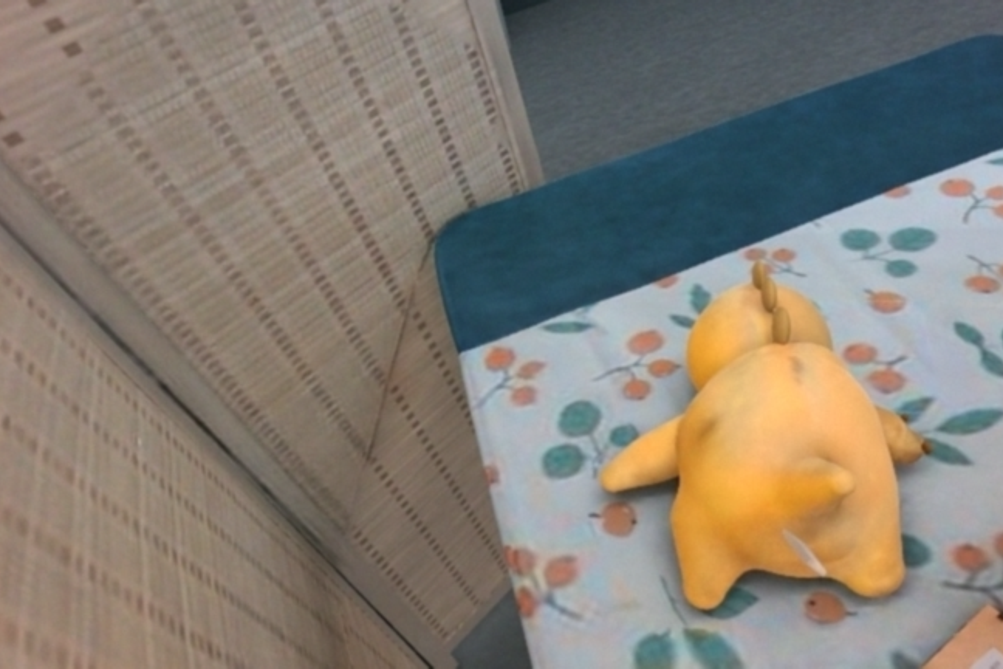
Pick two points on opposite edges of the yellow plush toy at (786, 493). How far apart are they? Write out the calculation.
True size: about 16.3 cm
Opposite edges: (693, 384), (874, 596)
Size in the image = sqrt((874 - 693)^2 + (596 - 384)^2) = 279 px
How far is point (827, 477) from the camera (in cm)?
29.4
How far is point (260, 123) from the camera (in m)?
0.57
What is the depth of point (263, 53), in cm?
54.9
